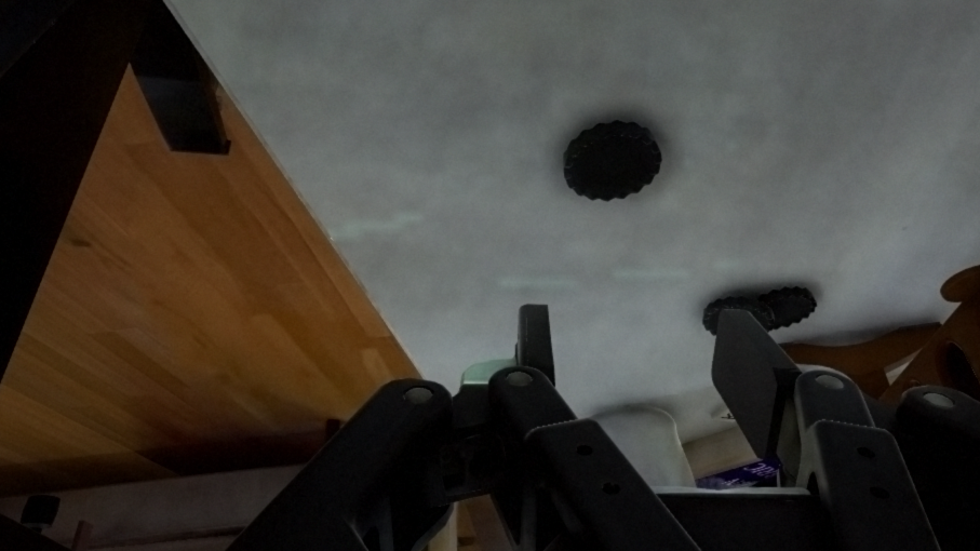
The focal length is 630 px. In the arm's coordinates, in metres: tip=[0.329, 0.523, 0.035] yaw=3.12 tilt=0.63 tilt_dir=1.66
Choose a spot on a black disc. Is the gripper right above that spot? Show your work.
Black disc: pixel (587, 160)
Spot straight below the gripper: (596, 164)
Gap right in the image: about -0.003 m
Gap up in the image: about 0.002 m
Image right, in the arm's axes = (cos(yaw), sin(yaw)) = (cos(3.12), sin(3.12)) = (-1.000, 0.022)
Image up, in the arm's axes = (-sin(yaw), cos(yaw)) = (-0.022, -1.000)
Move = gap right * image right + gap up * image up = -0.003 * (-1.000, 0.022) + 0.002 * (-0.022, -1.000) = (0.003, -0.002) m
New position = tip + move = (0.329, 0.523) + (0.003, -0.002) = (0.332, 0.521) m
Length of the move = sqrt(0.003^2 + (-0.002)^2) = 0.004 m
Lined up (within 0.02 m)? 0.004 < 0.02, so yes
